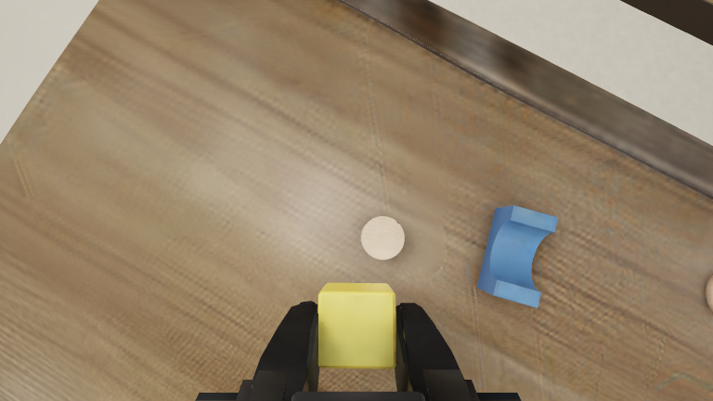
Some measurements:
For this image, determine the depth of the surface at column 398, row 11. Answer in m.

0.259m

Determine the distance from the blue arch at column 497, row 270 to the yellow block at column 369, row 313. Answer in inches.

5.3in

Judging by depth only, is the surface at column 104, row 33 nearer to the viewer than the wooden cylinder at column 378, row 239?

No

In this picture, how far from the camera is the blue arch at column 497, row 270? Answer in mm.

227mm

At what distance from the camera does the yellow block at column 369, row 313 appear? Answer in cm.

12.8cm

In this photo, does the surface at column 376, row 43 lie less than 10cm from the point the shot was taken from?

No

